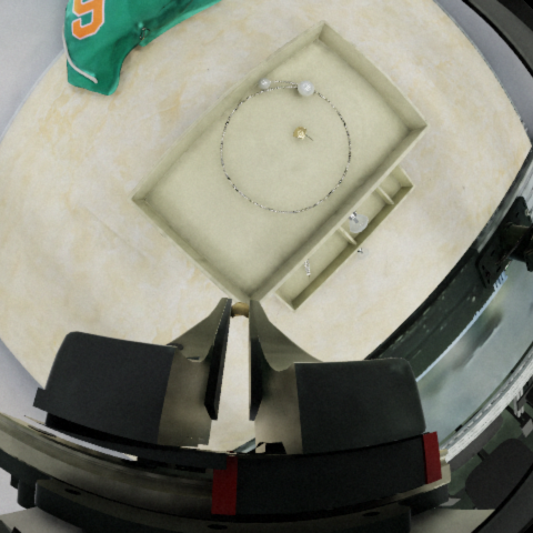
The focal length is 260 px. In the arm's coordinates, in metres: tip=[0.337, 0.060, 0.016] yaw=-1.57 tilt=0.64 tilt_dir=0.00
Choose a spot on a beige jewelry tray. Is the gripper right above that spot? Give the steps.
Beige jewelry tray: pixel (214, 230)
Where the gripper would land: (243, 263)
Gap right in the picture ≈ -0.024 m
Gap up in the picture ≈ 0.026 m
Picture right, in the arm's axes = (cos(yaw), sin(yaw)) = (cos(-1.57), sin(-1.57)) = (0.001, -1.000)
Picture up, in the arm's axes = (-sin(yaw), cos(yaw)) = (1.000, 0.001)
Move = gap right · picture right + gap up · picture up = -0.024 · (0.001, -1.000) + 0.026 · (1.000, 0.001) = (0.026, 0.024) m
Goal = tip + move = (0.337, 0.060) + (0.026, 0.024) = (0.363, 0.084) m
Distance to move = √(0.026² + 0.024²) = 0.035 m
Lined up (within 0.02 m)? 0.035 ≥ 0.02, so no
